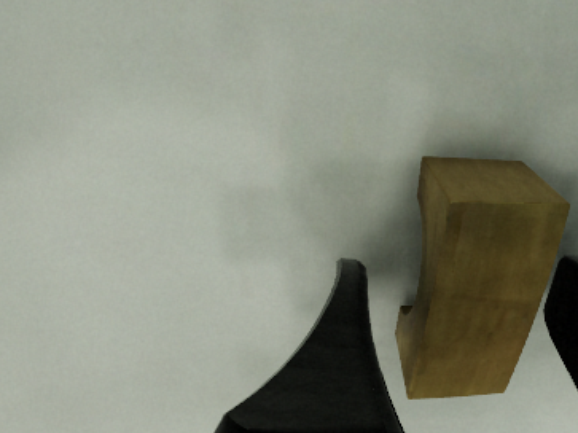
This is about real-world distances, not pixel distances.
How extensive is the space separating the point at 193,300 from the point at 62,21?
0.090 meters

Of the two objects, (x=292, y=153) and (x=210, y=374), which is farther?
(x=210, y=374)

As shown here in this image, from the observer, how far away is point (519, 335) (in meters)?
0.099

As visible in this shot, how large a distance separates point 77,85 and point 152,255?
0.177 ft

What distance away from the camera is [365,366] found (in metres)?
0.065

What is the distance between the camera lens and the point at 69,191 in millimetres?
121

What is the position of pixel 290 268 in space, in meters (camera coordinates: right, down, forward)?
(0.000, 0.015, 0.127)

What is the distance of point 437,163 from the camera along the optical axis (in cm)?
10.3

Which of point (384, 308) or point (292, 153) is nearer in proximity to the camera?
point (292, 153)

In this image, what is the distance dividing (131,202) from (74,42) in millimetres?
48

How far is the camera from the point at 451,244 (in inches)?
3.46

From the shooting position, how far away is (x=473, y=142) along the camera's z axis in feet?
0.349

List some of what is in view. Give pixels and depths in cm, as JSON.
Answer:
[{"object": "wooden block", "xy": [476, 250], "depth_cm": 8.8}]

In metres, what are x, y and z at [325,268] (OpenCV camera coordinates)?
(0.010, 0.015, 0.126)

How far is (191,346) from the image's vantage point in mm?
144

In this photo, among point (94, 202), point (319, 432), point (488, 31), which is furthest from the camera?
point (94, 202)

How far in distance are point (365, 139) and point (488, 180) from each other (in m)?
0.032

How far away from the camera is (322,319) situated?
8.1 centimetres
